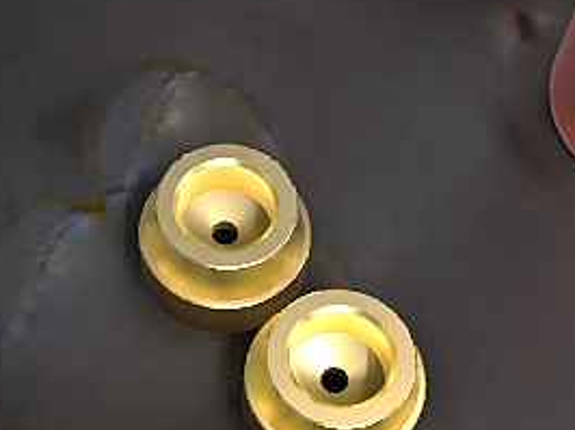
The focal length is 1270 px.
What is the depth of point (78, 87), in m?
0.33
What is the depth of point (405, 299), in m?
0.31
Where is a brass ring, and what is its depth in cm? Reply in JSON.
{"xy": [364, 344], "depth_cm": 28.5}
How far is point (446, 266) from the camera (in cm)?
30.9
